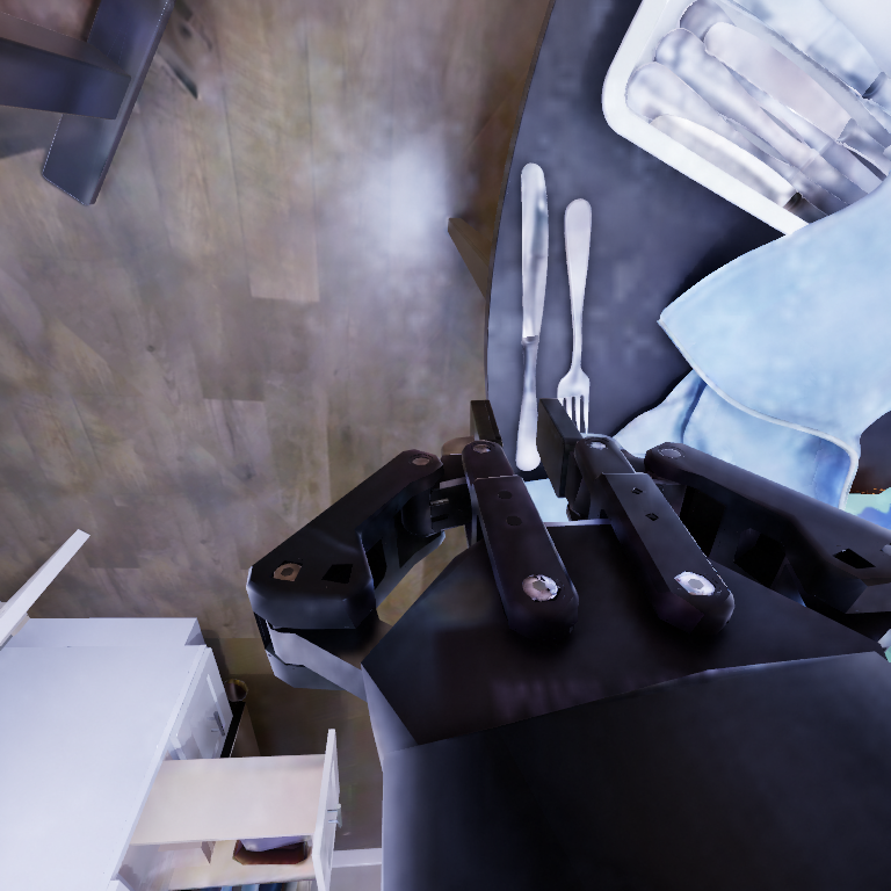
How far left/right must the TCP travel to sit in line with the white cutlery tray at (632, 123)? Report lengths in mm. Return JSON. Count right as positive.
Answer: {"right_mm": 66}
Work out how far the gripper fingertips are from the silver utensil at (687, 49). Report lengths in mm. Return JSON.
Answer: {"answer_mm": 222}
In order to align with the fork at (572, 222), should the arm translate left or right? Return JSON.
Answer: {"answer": "right"}
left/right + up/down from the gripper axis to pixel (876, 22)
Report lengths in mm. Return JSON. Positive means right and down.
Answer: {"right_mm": 188, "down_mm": -154}
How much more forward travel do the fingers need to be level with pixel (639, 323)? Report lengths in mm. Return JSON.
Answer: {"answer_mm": 160}
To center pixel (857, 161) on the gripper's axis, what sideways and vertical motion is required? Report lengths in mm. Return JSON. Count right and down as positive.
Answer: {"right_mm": 222, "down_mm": -99}
